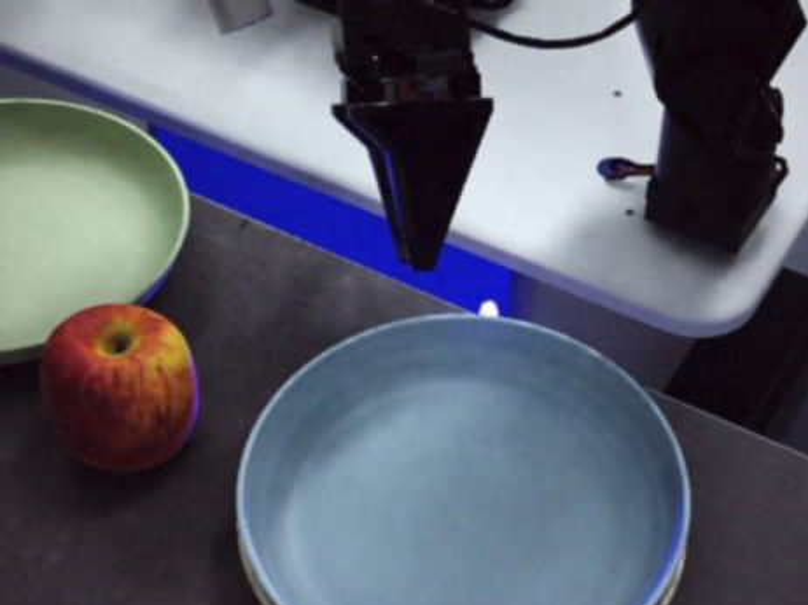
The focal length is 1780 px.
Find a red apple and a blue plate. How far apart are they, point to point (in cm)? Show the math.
Red apple: at (135, 392), depth ~ 78.3 cm
Blue plate: at (438, 497), depth ~ 79.9 cm
Difference across the image ~ 14.1 cm
Depth difference = 79.9 - 78.3 = 1.6 cm
Distance = sqrt(difference across the image**2 + depth difference**2) = sqrt(14.1**2 + 1.6**2) = 14.2 cm
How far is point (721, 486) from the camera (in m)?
0.83
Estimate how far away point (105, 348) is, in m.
0.80
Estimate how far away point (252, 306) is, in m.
0.91
